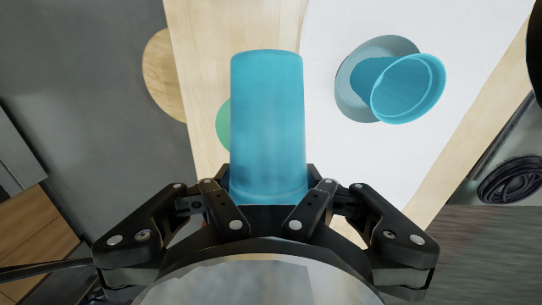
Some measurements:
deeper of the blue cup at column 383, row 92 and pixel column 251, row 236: the blue cup at column 383, row 92
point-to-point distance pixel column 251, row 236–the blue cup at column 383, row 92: 30.3 cm
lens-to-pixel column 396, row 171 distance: 39.5 cm
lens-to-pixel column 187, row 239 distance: 8.0 cm
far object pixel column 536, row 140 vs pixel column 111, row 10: pixel column 111, row 10
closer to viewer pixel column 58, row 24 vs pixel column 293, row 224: pixel column 293, row 224
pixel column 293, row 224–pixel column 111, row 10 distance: 169.4 cm
